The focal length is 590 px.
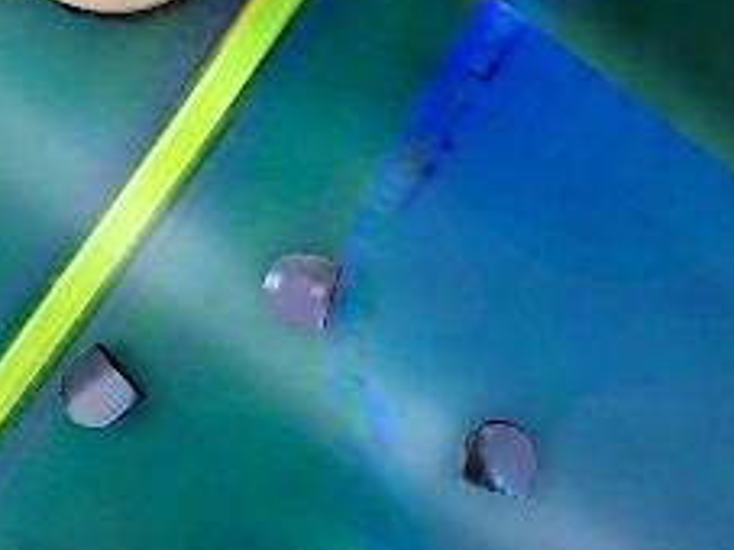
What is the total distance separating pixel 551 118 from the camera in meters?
0.152

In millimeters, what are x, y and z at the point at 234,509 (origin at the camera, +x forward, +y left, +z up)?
(147, 34, -62)

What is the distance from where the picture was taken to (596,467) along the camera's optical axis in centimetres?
14.3

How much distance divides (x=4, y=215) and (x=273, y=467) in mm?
95

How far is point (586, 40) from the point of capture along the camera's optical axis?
6.37 inches

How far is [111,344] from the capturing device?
0.153 m

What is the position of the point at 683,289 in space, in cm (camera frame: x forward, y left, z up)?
(14.6, -8.0, -0.5)

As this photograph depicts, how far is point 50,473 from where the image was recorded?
151mm

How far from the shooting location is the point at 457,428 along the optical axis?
146mm

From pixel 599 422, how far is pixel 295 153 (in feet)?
0.338

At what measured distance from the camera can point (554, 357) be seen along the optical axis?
146mm

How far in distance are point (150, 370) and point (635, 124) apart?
13.8 centimetres

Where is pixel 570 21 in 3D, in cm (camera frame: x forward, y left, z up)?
(16.2, -5.4, 6.5)

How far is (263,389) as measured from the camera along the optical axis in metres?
0.150

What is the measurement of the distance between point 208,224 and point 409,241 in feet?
0.169

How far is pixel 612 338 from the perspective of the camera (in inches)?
5.75

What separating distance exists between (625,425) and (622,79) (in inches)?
3.56
